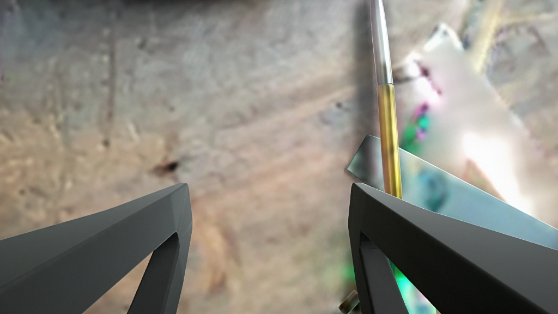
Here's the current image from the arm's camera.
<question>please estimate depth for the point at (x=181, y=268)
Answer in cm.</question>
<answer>9.8 cm</answer>
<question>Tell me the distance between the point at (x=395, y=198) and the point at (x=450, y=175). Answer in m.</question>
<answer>0.112 m</answer>
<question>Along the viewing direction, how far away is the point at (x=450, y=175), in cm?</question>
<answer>18.1 cm</answer>
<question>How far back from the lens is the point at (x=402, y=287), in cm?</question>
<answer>15.7 cm</answer>
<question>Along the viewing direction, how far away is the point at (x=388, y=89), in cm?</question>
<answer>17.0 cm</answer>
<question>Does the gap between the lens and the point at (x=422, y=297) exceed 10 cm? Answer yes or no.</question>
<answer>Yes</answer>
